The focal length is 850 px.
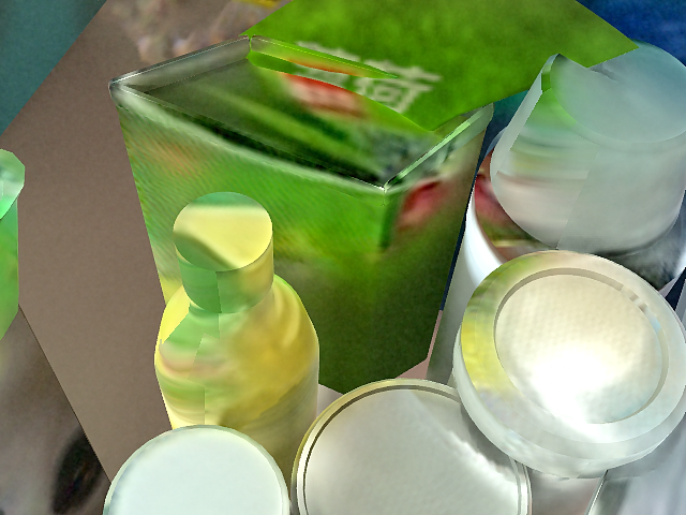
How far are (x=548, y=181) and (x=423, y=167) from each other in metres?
0.044

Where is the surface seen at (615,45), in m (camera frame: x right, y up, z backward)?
(0.073, 0.057, -0.228)

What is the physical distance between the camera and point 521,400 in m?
0.207

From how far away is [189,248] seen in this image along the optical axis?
20.9 cm

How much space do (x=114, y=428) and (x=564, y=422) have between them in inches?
48.32

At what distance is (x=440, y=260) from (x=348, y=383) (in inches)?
3.28

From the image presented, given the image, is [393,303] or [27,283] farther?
[27,283]

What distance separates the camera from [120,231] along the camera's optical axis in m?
1.554

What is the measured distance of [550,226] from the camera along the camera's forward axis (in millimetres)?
245

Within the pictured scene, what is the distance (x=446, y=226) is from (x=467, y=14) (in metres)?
0.083

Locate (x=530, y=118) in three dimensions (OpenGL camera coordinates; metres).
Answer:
(0.052, 0.039, -0.238)

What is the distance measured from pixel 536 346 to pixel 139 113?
15.5cm

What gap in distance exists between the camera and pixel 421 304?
0.348 m

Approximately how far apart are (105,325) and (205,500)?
1.313 m

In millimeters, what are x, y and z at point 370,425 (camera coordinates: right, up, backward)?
(7, -44, -223)

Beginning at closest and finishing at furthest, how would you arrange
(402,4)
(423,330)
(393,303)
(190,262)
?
(190,262) → (402,4) → (393,303) → (423,330)

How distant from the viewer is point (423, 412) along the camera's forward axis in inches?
8.89

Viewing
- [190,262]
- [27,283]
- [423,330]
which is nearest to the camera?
[190,262]

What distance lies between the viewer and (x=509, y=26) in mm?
244

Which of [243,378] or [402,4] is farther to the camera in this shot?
[402,4]

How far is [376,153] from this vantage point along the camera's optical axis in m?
0.274

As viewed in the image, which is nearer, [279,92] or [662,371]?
[662,371]

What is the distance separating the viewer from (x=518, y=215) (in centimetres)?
25.1
